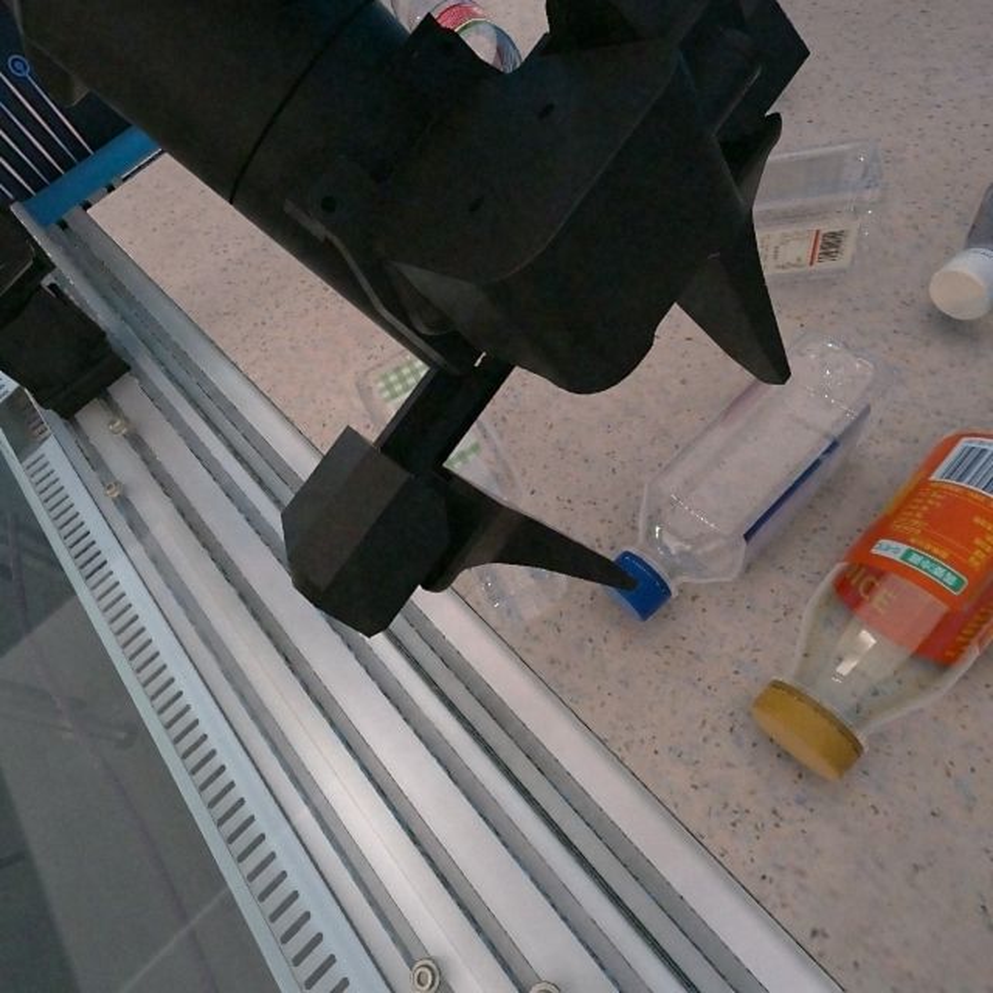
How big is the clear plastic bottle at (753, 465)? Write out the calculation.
Actual size ~ 14.3 cm
Endpoints: (647, 573), (867, 352)
Size in the image = sqrt((867 - 647)**2 + (573 - 352)**2) = 312 px
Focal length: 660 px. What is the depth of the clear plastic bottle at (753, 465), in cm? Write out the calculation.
Distance = focal length * actual size / size in the image = 660 * 14.3 / 312 = 30.2 cm
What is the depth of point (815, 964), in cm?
25.1
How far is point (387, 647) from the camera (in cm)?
34.3
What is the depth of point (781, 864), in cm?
25.9
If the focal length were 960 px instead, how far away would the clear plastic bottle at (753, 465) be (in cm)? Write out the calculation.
Distance = focal length * actual size / size in the image = 960 * 14.3 / 312 = 44.0 cm
